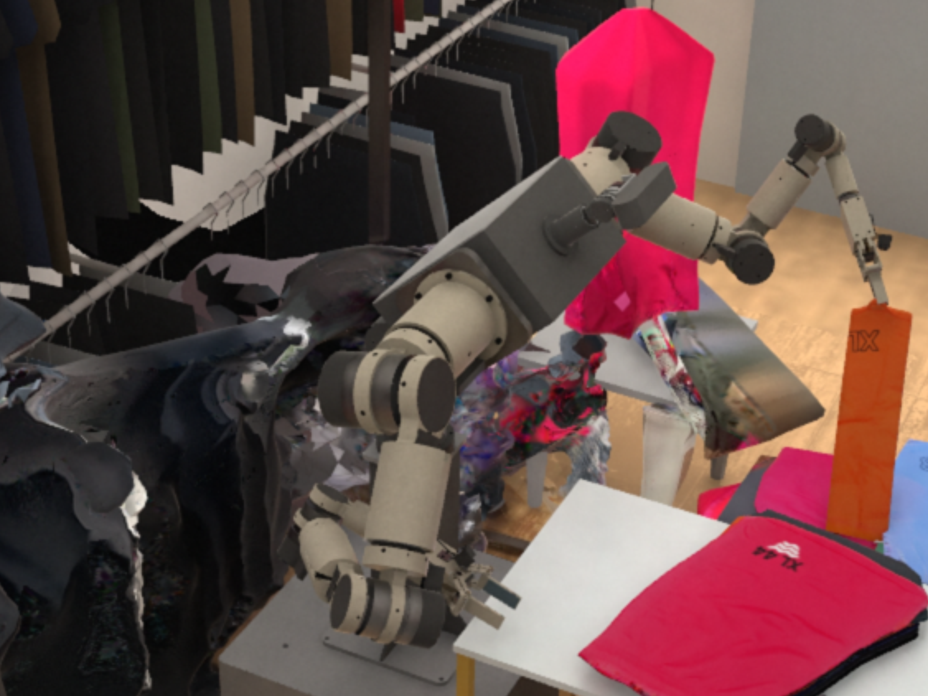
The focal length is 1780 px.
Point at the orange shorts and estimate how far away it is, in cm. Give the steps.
Position in the image: (874, 340)
Opposite edges: (855, 537), (882, 303)
Size in pixels = sqrt((882 - 855)^2 + (537 - 303)^2) = 236 px
Real size: about 42.2 cm
Depth = focal length * real size / size in pixels = 1780 * 42.2 / 236 = 318.3 cm
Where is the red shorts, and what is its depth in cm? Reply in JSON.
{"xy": [699, 624], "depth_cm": 259.4}
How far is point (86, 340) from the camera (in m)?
3.467
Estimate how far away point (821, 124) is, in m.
3.210
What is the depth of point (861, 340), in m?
3.228
